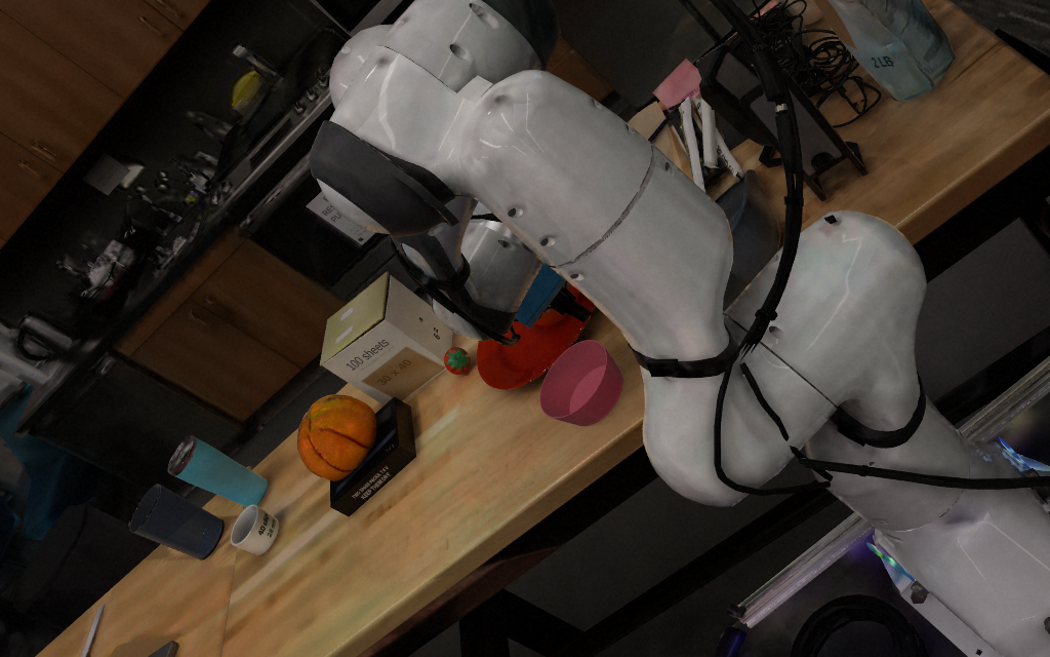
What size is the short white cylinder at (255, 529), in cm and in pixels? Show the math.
True size: about 7.5 cm
Edge pixels: (245, 550), (265, 511)
Size in pixels = sqrt((265 - 245)^2 + (550 - 511)^2) = 44 px
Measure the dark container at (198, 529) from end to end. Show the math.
True size: about 17.9 cm
Edge pixels: (137, 504), (217, 544)
Size in pixels = sqrt((217 - 137)^2 + (544 - 504)^2) = 89 px
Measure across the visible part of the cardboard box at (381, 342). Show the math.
True size: about 19.3 cm
Edge pixels: (347, 304), (420, 387)
Size in pixels = sqrt((420 - 347)^2 + (387 - 304)^2) = 111 px
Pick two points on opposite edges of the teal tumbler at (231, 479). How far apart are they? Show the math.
True size: about 19.1 cm
Edge pixels: (174, 451), (264, 496)
Size in pixels = sqrt((264 - 174)^2 + (496 - 451)^2) = 101 px
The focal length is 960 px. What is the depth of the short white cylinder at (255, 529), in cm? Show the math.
Depth = focal length * true size / size in pixels = 960 * 7.5 / 44 = 163.6 cm
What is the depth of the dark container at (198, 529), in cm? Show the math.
Depth = focal length * true size / size in pixels = 960 * 17.9 / 89 = 193.1 cm
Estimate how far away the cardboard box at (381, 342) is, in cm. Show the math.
Depth = focal length * true size / size in pixels = 960 * 19.3 / 111 = 166.9 cm
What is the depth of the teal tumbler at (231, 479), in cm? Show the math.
Depth = focal length * true size / size in pixels = 960 * 19.1 / 101 = 181.5 cm
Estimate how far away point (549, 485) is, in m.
1.260
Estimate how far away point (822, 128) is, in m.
1.105
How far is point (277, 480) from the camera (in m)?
1.872
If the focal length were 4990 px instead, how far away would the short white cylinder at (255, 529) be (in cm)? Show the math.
Depth = focal length * true size / size in pixels = 4990 * 7.5 / 44 = 850.6 cm
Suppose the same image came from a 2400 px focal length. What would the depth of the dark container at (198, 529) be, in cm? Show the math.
Depth = focal length * true size / size in pixels = 2400 * 17.9 / 89 = 482.7 cm
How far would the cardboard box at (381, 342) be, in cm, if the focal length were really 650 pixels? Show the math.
Depth = focal length * true size / size in pixels = 650 * 19.3 / 111 = 113.0 cm
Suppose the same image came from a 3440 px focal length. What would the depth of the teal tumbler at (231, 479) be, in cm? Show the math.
Depth = focal length * true size / size in pixels = 3440 * 19.1 / 101 = 650.5 cm
